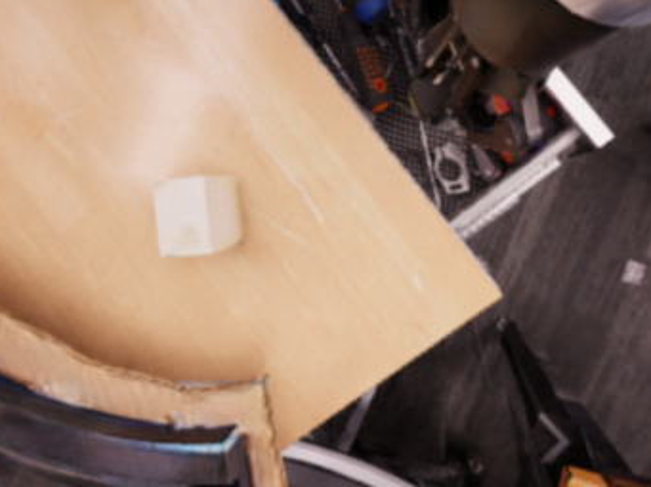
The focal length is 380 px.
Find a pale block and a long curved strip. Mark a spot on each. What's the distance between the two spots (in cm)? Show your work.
Pale block: at (178, 203), depth: about 25.8 cm
Long curved strip: at (109, 451), depth: about 23.8 cm
Gap across the image: about 16.0 cm
Depth gap = 25.8 - 23.8 = 2.0 cm
Straight-line distance = sqrt(gap across the image^2 + depth gap^2) = sqrt(16.0^2 + 2.0^2) = 16.1 cm
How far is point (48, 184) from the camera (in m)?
0.324
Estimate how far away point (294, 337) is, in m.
0.299
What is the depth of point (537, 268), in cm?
111.4
